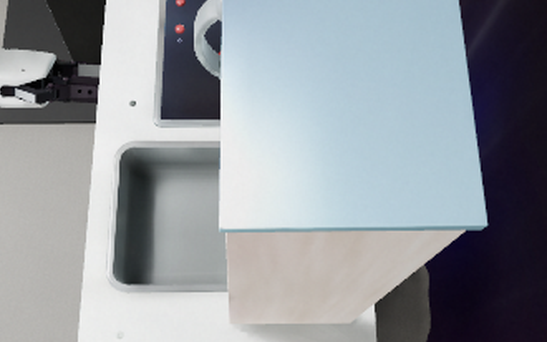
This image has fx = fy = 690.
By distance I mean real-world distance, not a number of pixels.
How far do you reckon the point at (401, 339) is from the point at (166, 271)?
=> 33.9 inches or so.
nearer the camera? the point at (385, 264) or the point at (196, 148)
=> The point at (385, 264) is the nearer one.
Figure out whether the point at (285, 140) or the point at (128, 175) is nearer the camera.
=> The point at (285, 140), I think.
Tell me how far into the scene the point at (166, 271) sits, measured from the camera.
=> 29.9 inches from the camera.
